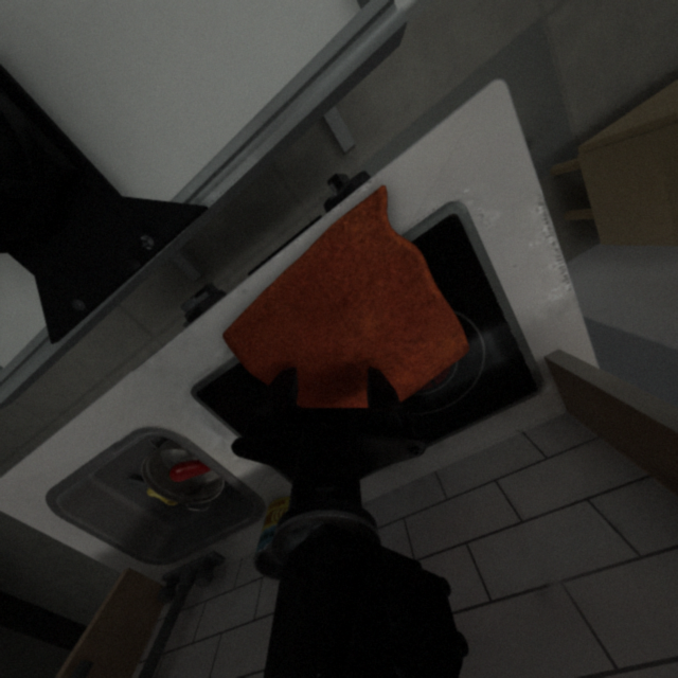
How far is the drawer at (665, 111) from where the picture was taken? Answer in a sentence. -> The distance from the camera to the drawer at (665, 111) is 37.7 cm.
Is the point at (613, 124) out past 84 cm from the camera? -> Nope
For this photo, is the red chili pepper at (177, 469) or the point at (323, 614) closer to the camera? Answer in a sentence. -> Of the red chili pepper at (177, 469) and the point at (323, 614), the one in front from the camera's view is the point at (323, 614).
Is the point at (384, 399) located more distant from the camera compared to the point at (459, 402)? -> Nope
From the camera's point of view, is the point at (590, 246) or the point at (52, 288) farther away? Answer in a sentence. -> Between the point at (52, 288) and the point at (590, 246), the more distant from the lens is the point at (590, 246).
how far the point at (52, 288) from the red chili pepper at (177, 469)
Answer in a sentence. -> The distance from the point at (52, 288) to the red chili pepper at (177, 469) is 23.1 cm.
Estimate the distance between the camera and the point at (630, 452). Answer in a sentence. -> Measured from the camera, the point at (630, 452) is 18.7 cm away.
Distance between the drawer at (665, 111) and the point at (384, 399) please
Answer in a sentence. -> The Euclidean distance from the drawer at (665, 111) to the point at (384, 399) measures 64.9 cm.
